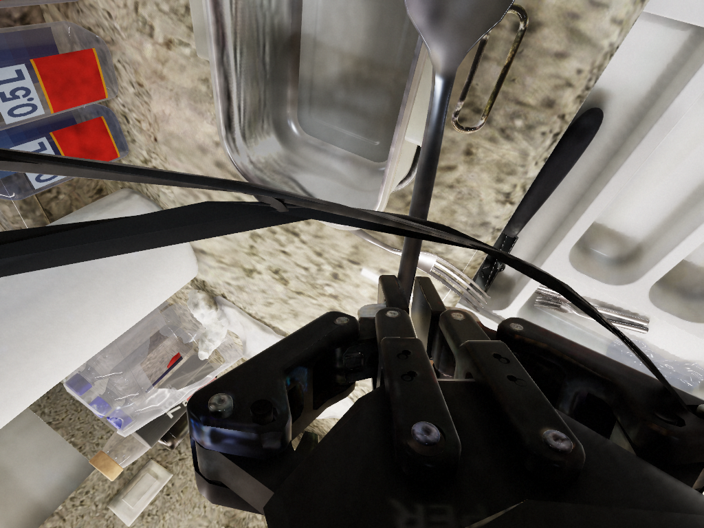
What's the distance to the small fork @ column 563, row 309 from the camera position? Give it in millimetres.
It's 385 millimetres away.
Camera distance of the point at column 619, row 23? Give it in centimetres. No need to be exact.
It's about 17 centimetres away.
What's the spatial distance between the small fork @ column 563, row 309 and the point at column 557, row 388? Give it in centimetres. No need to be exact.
31 centimetres or so.
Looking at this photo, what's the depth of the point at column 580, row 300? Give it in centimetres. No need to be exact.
About 8 centimetres.
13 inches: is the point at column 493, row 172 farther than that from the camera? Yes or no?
No
